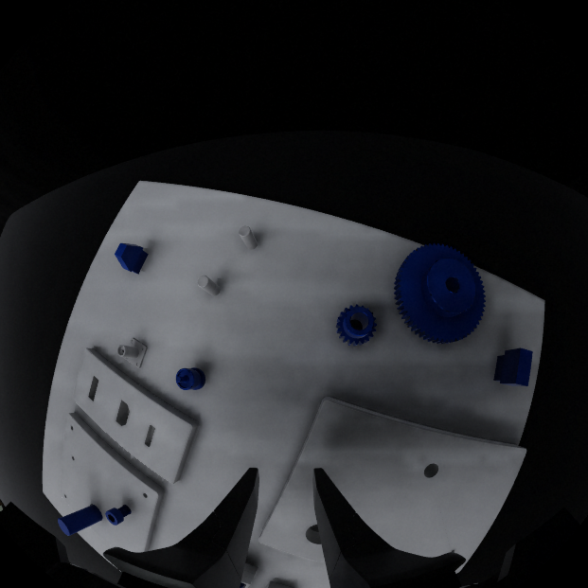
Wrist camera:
The distance from the large blue peg seen at [94, 507] to point [185, 484] is 4.3 inches.
The real-world distance between point [251, 439] and the small blue block seen at [133, 262] is approximately 5.9 inches.
Depth comparison of the small blue block seen at [133, 262] and point [185, 484]: the farther is the small blue block seen at [133, 262].
The estimated distance from point [67, 292] to point [86, 333] is 2.8 inches.
The depth of the large blue peg seen at [94, 507] is 4.3 inches.
The camera is separated from point [86, 333] by 6.5 inches.
Measured in 3D, the distance from point [223, 217] to point [240, 417] is 5.4 inches.
